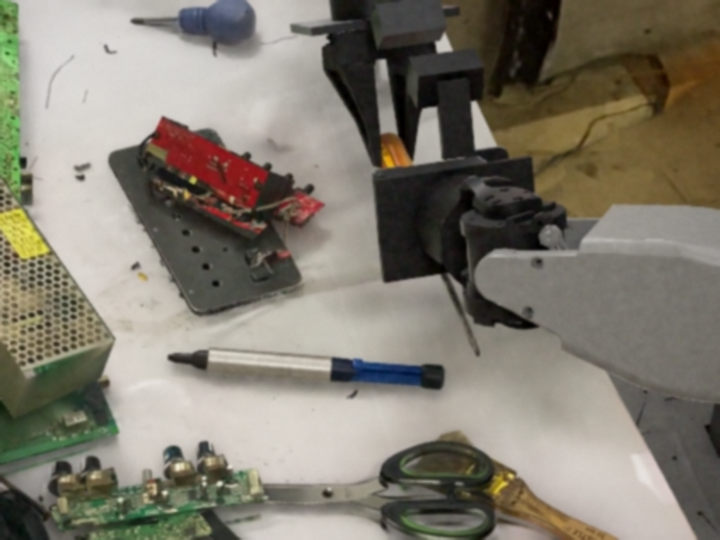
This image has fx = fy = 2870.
The scene depth at the small red circuit board @ (303, 215) is 7 feet.
Comparing the blue stubby screwdriver @ (241, 17) with the narrow green board @ (68, 485), the object at greater depth is the blue stubby screwdriver.
In camera coordinates, the point at (512, 511) has a depth of 6 feet.
The picture puts the point at (173, 499) at a depth of 6 feet.
Relative to the camera, the red circuit board assembly @ (187, 159) sits at a depth of 7 feet.
